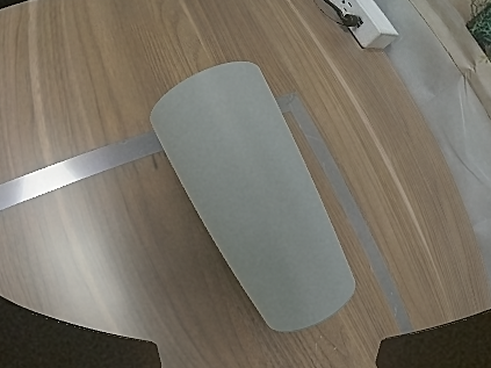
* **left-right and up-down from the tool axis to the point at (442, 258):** right: 10.3 inches and down: 3.6 inches
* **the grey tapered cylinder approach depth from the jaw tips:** 3.2 inches
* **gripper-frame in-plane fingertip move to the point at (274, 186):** right: 0.2 inches and up: 1.8 inches
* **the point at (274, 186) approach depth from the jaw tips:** 3.4 inches
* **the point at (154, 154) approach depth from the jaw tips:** 5.7 inches
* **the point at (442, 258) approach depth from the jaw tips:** 9.8 inches
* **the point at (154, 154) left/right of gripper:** left
